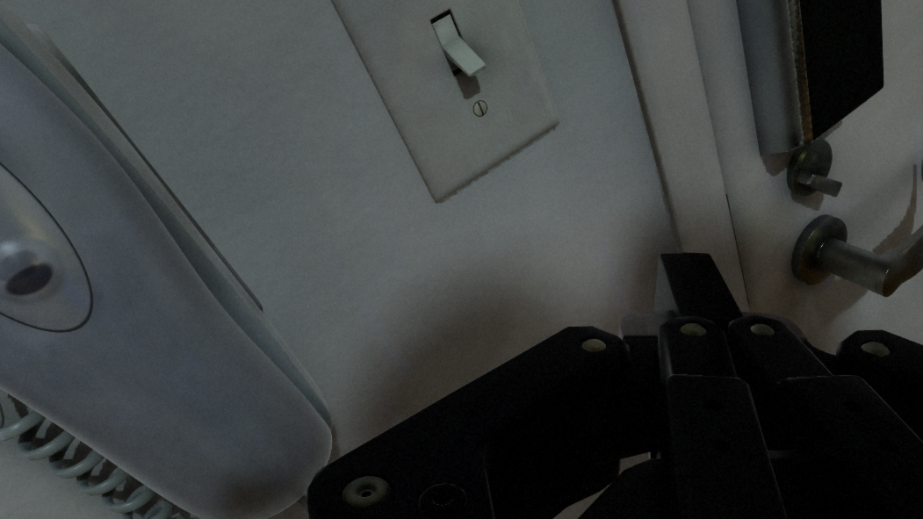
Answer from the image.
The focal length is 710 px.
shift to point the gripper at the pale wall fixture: left by 0.067 m, up by 0.038 m
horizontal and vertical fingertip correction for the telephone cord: left by 0.197 m, down by 0.076 m
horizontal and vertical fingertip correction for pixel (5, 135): left by 0.154 m, up by 0.036 m
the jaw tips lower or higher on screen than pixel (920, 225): lower
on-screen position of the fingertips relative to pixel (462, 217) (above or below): below
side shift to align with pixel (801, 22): right by 0.097 m
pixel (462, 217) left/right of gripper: left
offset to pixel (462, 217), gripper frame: left by 0.070 m, down by 0.036 m, forward by 0.154 m
